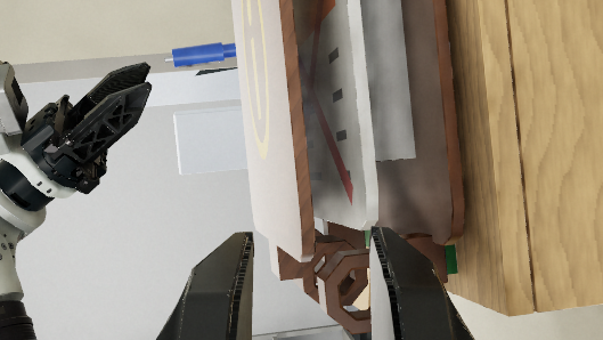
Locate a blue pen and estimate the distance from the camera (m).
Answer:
(211, 56), 0.557 m

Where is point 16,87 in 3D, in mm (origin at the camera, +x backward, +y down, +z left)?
(-567, -63, 218)

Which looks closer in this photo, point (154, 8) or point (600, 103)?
point (600, 103)

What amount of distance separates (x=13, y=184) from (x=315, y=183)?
40.0 cm

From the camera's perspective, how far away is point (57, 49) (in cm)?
102.0

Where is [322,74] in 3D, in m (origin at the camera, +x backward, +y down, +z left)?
(-0.203, -0.026, -0.006)

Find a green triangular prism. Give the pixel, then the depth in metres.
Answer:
(450, 269), 0.182 metres

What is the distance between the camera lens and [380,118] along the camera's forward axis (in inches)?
7.31

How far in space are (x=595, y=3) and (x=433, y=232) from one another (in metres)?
0.062

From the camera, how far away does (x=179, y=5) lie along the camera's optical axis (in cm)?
104.0

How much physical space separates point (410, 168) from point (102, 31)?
0.909 metres

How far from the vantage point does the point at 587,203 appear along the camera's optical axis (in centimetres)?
15.8

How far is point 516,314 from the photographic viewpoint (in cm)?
15.5

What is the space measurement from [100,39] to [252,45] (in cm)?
86.0

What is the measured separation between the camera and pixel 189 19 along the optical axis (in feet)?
3.426

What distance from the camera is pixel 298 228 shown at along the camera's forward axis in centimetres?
16.4

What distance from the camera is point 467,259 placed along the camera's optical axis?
17.5 centimetres

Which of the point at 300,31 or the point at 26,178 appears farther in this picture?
the point at 26,178

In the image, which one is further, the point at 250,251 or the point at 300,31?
the point at 300,31
